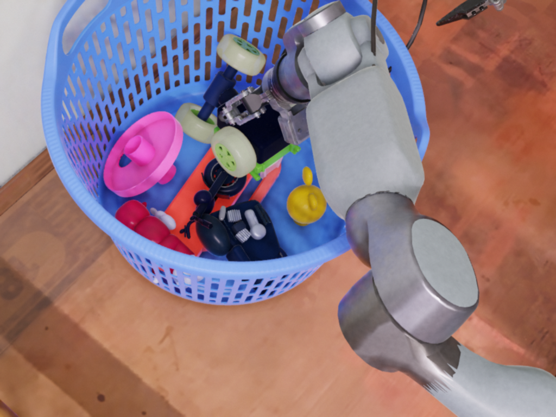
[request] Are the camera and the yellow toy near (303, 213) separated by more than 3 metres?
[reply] no
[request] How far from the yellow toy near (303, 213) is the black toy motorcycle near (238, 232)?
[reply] approx. 0.10 metres
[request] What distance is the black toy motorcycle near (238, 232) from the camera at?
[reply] approx. 1.28 metres
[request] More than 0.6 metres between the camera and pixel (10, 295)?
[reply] yes
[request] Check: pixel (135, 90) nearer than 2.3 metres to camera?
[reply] yes
